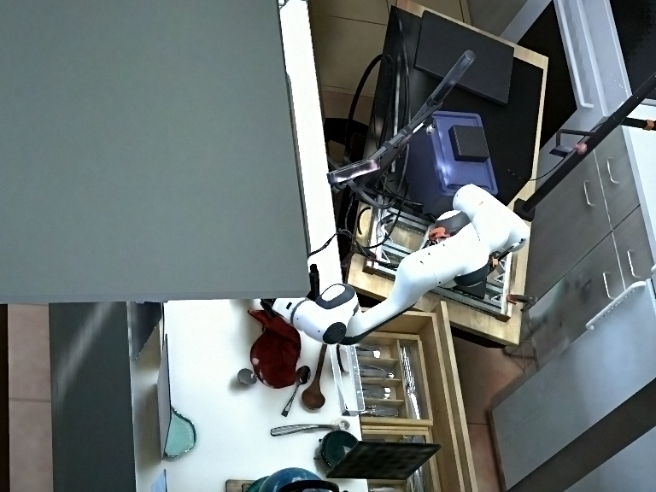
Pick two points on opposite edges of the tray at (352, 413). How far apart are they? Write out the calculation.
Real span ≈ 7.2 cm
Opposite edges: (334, 381), (360, 377)
Span in pixels = sqrt((360 - 334)^2 + (381 - 377)^2) = 26 px
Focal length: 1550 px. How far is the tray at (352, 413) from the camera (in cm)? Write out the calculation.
Depth = focal length * real span / span in pixels = 1550 * 7.2 / 26 = 429.2 cm
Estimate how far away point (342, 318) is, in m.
4.13
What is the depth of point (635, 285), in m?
4.78
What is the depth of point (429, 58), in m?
5.32
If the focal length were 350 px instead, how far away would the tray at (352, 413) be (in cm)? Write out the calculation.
Depth = focal length * real span / span in pixels = 350 * 7.2 / 26 = 96.9 cm
